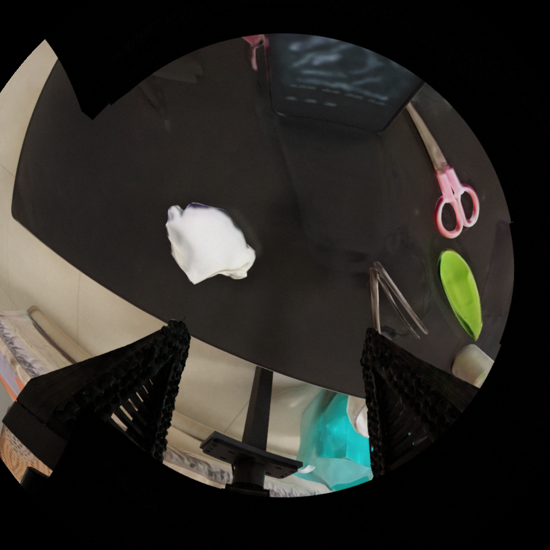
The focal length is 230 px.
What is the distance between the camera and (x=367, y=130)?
0.127 metres

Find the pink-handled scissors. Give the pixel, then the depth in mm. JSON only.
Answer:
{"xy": [435, 158], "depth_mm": 128}

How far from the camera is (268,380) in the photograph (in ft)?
1.991

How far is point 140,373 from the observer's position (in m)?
0.063

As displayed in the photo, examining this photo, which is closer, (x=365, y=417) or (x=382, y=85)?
(x=382, y=85)

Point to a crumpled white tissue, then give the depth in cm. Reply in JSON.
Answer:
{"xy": [217, 238], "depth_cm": 13.6}

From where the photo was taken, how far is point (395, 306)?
0.156 meters

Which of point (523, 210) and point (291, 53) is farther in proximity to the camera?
point (291, 53)

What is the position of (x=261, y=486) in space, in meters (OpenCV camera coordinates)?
(-0.025, 0.395, 0.294)

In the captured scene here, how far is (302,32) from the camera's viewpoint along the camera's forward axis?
9 millimetres

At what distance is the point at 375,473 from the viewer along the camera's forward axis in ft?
0.203

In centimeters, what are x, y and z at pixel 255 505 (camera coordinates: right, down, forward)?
(-0.1, 1.6, 1.0)

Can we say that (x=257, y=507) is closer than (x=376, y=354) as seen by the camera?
Yes

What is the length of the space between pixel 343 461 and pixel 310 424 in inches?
10.52

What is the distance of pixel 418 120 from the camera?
12.1cm

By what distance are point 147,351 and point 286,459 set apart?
0.472m

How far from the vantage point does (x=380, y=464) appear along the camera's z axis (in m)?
0.061

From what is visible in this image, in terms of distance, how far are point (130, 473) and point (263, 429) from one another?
1.787 feet

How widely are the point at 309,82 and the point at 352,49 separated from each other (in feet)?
0.116
